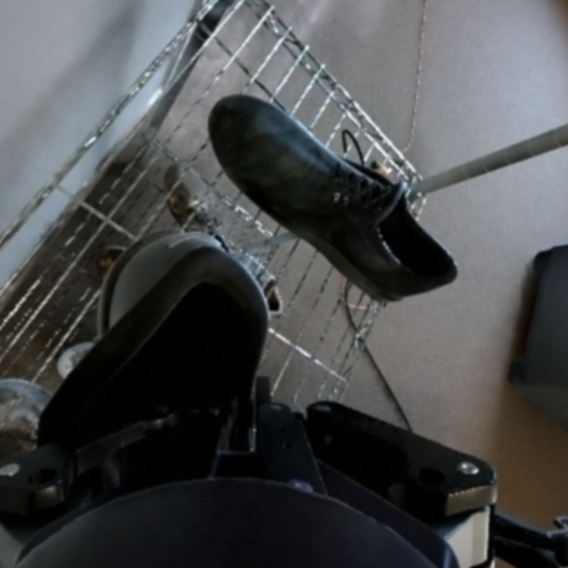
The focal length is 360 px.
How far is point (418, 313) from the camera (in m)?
1.41
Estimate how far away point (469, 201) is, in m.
1.64
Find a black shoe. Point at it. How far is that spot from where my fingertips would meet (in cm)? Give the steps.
Where the fingertips would meet: at (246, 396), depth ≈ 17.8 cm
Black shoe: at (314, 199), depth ≈ 36.3 cm
Forward = object depth - fingertip depth = 36.3 - 17.8 = 18.5 cm
Right of the fingertips ≈ 6.5 cm
Down from the fingertips ≈ -14.5 cm
Total distance = sqrt(forward^2 + right^2 + down^2) = sqrt(18.5^2 + 6.5^2 + (-14.5)^2) = 24.4 cm
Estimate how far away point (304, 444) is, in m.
0.10
